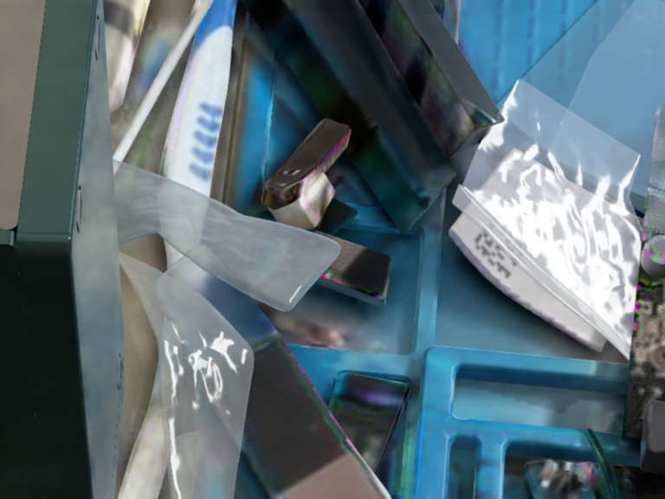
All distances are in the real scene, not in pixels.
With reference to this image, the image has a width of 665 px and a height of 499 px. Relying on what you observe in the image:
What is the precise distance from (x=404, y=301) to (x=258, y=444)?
0.053 m

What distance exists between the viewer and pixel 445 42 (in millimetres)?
542

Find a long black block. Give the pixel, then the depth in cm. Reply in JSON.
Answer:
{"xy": [377, 101], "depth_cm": 54.3}

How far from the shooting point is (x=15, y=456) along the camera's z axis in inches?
11.15

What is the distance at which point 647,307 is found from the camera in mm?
518

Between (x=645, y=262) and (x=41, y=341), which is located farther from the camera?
(x=645, y=262)

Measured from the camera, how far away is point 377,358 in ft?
1.706

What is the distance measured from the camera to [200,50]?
0.551 metres

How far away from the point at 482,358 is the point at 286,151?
2.88 inches

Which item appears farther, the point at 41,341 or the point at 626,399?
the point at 626,399

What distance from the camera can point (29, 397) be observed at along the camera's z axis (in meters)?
0.273

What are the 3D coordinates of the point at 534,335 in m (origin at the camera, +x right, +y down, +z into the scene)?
(0.046, 0.020, 0.528)

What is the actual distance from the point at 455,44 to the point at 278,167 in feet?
0.167

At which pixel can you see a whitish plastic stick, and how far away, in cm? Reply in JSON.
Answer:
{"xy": [198, 7], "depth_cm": 55.4}

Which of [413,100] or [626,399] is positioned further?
[413,100]

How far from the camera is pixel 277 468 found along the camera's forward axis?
1.645 feet

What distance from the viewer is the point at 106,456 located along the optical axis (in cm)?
31.0

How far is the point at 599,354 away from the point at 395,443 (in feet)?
0.171

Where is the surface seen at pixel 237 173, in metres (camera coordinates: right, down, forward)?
(-0.022, -0.018, 0.542)
